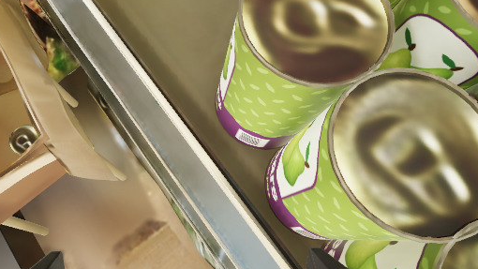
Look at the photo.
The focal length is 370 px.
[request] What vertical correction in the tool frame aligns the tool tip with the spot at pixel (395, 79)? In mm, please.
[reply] up by 40
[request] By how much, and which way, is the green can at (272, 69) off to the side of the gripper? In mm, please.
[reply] right by 30
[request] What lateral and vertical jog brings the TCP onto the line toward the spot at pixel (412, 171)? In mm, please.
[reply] right by 72 and up by 17
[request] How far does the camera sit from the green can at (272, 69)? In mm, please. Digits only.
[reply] 129
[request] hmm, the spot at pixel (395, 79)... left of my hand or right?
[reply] right
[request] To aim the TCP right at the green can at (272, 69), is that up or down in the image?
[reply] up
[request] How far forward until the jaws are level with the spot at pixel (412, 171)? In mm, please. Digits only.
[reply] 21
